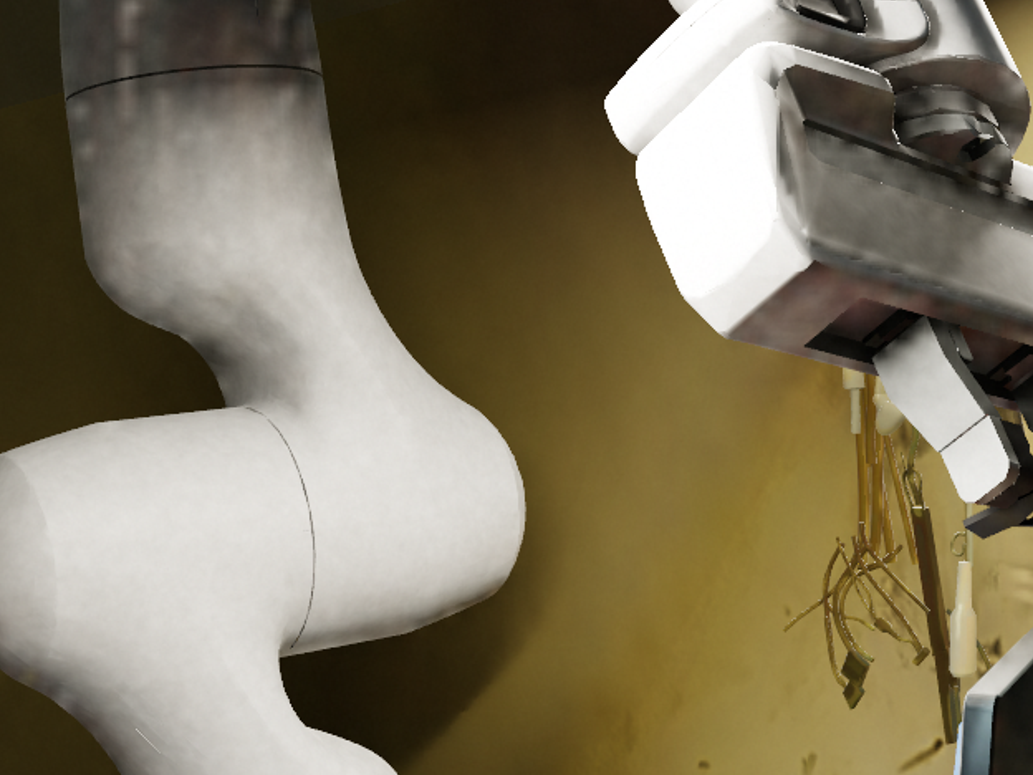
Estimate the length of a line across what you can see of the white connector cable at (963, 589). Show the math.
Physical size ≈ 5.9 cm
Edges: (963, 531), (963, 676)
Size in pixels = 676 - 531 = 145 px
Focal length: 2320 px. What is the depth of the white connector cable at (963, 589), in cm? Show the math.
Distance = focal length × physical size / size in pixels = 2320 × 5.9 / 145 = 94.4 cm
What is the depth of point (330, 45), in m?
1.21
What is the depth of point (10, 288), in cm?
139.5
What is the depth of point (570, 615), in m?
1.13
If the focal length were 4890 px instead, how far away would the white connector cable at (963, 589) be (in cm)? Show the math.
Distance = focal length × physical size / size in pixels = 4890 × 5.9 / 145 = 199.0 cm
